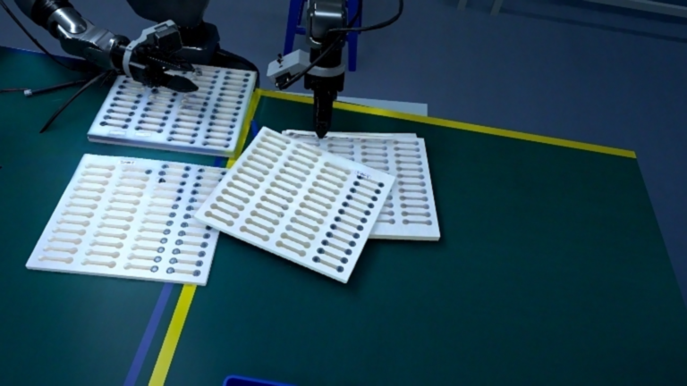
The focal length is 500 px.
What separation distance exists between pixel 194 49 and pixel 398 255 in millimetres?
633

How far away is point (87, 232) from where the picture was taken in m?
0.72

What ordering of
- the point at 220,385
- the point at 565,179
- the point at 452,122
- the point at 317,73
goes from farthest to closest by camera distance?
the point at 452,122 → the point at 565,179 → the point at 317,73 → the point at 220,385

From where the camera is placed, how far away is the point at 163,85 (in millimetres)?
843

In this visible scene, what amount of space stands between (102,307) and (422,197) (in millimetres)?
493

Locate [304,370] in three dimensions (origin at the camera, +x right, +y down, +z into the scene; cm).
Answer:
(-4.9, 22.5, 63.2)

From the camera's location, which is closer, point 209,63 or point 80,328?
point 80,328

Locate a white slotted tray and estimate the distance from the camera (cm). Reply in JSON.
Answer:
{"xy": [189, 108], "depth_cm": 88.6}

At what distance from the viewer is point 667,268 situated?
0.79m

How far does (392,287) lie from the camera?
719mm

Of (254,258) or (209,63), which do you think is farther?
(209,63)

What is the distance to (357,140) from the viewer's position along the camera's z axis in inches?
34.26

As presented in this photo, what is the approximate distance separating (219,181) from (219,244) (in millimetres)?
117

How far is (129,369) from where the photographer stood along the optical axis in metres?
0.61

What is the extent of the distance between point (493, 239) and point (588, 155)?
0.993ft

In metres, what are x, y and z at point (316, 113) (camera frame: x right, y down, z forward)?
(-0.042, -0.124, 0.769)

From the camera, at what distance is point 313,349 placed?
650 mm

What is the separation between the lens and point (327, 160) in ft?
2.70
